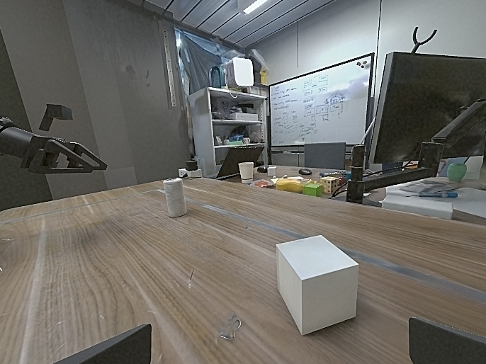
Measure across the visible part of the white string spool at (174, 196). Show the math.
Physical size ≈ 10.7 cm
Edge pixels: (172, 178), (177, 217)
Apparent size = √((177 − 172)² + (217 − 178)²) = 39 px
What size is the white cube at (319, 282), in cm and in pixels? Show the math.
Physical size ≈ 9.5 cm
Edge pixels: (280, 291), (358, 275)
Apparent size = √((358 − 280)² + (291 − 275)²) = 80 px
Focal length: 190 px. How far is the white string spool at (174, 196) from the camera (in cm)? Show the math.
Depth = focal length × physical size ÷ apparent size = 190 × 10.7 ÷ 39 = 52.1 cm
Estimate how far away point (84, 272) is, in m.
0.311
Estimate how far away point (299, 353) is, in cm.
17.6
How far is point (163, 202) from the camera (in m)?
0.666
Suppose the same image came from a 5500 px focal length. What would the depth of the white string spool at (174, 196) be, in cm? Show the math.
Depth = focal length × physical size ÷ apparent size = 5500 × 10.7 ÷ 39 = 1509.0 cm
